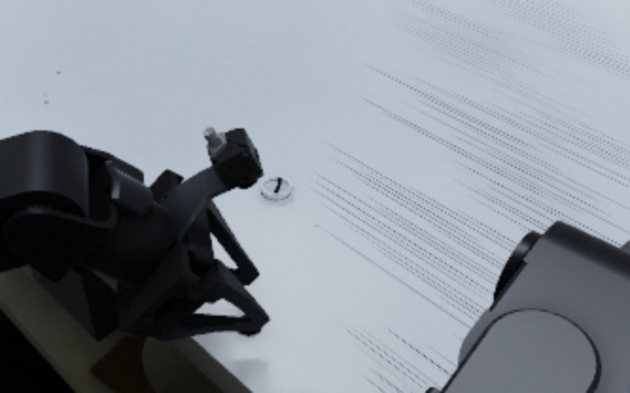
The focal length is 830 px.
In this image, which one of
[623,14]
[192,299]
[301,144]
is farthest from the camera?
[623,14]

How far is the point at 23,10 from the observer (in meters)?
0.96

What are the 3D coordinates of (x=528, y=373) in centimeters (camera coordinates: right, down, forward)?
(7.7, 6.4, 32.1)

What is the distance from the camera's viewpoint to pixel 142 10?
962 millimetres

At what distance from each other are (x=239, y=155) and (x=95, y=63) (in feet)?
1.48

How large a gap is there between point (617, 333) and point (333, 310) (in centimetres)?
31.1

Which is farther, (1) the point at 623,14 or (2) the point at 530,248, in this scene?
(1) the point at 623,14

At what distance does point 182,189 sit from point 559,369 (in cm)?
27.8

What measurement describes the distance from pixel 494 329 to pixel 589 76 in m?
0.59

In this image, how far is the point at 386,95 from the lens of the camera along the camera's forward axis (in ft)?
2.75

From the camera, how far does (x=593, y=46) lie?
2.970 feet

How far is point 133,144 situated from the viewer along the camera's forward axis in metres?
0.78

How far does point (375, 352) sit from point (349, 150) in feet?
0.74

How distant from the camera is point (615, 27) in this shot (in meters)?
0.93

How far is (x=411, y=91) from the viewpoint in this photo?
2.764ft

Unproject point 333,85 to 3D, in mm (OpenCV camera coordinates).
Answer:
(19, -114, 849)

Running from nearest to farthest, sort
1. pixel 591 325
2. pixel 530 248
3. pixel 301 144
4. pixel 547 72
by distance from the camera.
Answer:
pixel 591 325
pixel 530 248
pixel 301 144
pixel 547 72

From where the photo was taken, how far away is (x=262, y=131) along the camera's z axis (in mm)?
792

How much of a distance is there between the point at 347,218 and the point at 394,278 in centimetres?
7.4

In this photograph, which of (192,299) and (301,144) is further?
(301,144)

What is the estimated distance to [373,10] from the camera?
96.1 cm

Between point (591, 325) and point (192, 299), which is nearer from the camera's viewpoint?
point (591, 325)

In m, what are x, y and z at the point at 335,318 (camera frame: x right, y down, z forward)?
(0.014, 0.090, 0.629)
